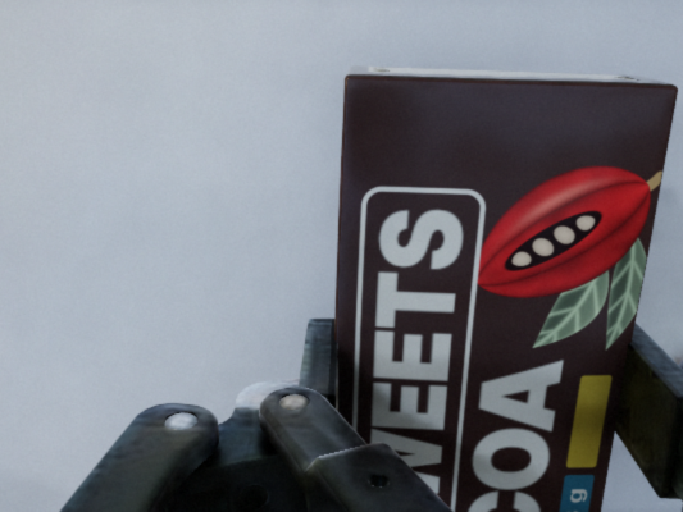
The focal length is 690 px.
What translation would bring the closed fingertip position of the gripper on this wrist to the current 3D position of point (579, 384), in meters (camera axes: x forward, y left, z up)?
(-0.019, -0.022, -0.006)

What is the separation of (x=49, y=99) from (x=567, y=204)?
0.153 m

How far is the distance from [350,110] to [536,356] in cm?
6.5

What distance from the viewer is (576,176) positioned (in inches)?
5.27

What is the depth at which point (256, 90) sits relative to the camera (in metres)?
0.202

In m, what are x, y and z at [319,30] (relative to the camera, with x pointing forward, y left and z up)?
(0.196, 0.006, 0.065)

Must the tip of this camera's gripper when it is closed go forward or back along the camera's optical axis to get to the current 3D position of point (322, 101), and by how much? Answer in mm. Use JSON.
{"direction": "forward", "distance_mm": 34}

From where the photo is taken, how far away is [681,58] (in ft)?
0.643

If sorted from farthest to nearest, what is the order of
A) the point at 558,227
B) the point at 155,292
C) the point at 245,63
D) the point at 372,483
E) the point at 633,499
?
1. the point at 633,499
2. the point at 155,292
3. the point at 245,63
4. the point at 558,227
5. the point at 372,483

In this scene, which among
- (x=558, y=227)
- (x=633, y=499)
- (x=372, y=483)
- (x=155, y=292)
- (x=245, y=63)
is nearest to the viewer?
(x=372, y=483)

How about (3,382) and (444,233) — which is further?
(3,382)

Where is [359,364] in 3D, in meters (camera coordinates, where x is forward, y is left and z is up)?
(0.149, -0.004, -0.024)

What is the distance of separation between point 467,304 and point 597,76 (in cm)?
5.4

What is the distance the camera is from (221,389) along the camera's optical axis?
0.767ft

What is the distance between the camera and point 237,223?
21.5 cm

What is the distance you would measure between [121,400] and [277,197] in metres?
0.091

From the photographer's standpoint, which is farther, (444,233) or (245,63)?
(245,63)

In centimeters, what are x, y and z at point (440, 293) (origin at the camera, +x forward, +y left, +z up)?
(14.2, -2.0, -0.8)

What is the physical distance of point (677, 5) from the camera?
192mm

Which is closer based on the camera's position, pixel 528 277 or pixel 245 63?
pixel 528 277

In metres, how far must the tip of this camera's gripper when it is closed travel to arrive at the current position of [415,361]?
0.025

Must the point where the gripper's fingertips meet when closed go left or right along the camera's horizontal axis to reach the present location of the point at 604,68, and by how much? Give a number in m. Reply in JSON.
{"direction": "right", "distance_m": 0.045}

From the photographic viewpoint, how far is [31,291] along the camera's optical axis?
0.224 meters

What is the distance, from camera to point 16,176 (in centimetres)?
21.2

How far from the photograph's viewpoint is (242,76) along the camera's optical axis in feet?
0.659

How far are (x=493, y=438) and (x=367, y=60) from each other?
0.362 ft

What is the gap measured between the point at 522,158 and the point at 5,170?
160mm
